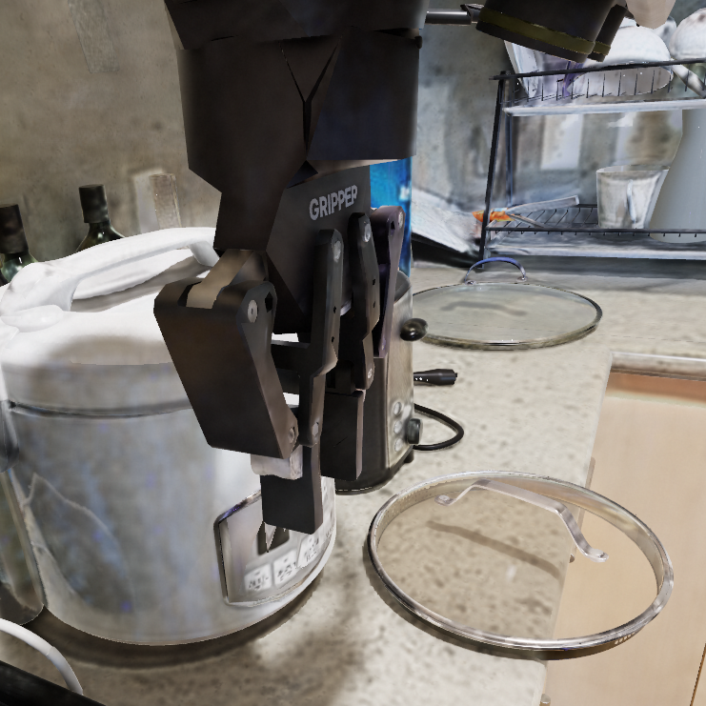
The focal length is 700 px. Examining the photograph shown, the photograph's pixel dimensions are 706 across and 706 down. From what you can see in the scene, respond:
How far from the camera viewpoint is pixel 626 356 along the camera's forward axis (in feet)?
3.305

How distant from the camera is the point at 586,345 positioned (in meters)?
1.028

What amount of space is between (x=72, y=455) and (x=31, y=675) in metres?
0.140

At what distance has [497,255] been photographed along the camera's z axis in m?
1.516

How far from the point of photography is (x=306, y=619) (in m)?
0.516

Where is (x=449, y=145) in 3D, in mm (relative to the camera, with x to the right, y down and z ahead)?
(197, -442, 1604)

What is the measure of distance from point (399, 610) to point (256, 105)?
1.411 ft

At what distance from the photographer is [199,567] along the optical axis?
0.434m

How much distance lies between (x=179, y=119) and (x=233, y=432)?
0.934 metres

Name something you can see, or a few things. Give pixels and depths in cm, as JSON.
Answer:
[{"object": "glass pot lid", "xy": [522, 535], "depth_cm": 55.7}]

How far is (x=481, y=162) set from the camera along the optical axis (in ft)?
5.227

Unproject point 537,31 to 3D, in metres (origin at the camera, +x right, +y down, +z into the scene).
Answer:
(0.037, -0.065, 0.157)

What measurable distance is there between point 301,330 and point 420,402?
2.149 ft

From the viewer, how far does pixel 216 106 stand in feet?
0.634

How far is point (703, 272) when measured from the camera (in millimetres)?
1328
